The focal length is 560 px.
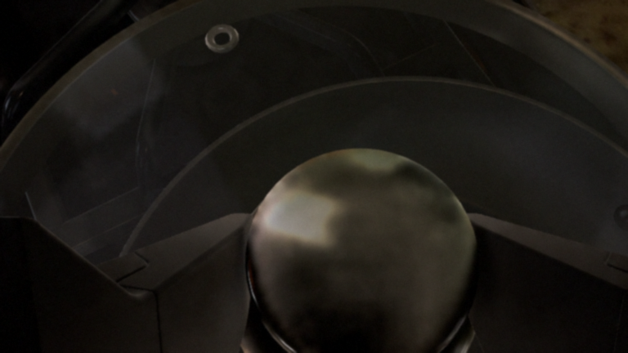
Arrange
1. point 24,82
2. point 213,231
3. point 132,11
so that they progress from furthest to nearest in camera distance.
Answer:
point 132,11, point 24,82, point 213,231

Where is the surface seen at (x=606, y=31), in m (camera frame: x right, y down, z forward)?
(0.169, -0.084, 0.326)

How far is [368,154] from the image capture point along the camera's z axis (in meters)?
0.098

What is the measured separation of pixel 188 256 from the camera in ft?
0.245

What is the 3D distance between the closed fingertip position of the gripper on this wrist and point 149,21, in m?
0.088

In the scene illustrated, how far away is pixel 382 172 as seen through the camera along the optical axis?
9.6 cm

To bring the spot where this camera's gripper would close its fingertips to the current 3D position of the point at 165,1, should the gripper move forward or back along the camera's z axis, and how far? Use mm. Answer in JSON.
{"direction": "forward", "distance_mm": 187}

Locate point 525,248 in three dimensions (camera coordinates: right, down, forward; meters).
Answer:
(0.030, 0.010, 0.080)

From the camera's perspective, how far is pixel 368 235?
9.2 cm

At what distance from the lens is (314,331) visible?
86 millimetres

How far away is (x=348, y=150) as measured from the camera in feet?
0.323

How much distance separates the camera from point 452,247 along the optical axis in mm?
91

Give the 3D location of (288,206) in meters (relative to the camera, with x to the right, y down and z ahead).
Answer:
(-0.004, 0.005, 0.094)

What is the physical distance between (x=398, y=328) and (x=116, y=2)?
0.754 ft

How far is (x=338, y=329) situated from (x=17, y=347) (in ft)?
0.177

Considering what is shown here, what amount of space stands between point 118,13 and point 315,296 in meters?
0.223

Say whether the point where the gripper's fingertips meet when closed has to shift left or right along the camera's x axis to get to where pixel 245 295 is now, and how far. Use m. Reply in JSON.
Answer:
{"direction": "left", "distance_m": 0.018}

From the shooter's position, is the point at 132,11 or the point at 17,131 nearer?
the point at 17,131

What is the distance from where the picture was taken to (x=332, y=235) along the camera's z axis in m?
0.092

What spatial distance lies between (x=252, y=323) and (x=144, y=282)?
48 millimetres

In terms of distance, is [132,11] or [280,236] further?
[132,11]

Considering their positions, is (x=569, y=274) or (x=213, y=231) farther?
(x=213, y=231)

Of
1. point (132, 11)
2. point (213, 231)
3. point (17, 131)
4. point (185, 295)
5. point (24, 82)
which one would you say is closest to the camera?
point (185, 295)

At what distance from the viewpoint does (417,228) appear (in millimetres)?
92

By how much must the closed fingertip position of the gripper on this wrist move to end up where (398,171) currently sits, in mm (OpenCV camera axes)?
(9, -14, -16)

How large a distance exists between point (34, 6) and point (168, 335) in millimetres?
342
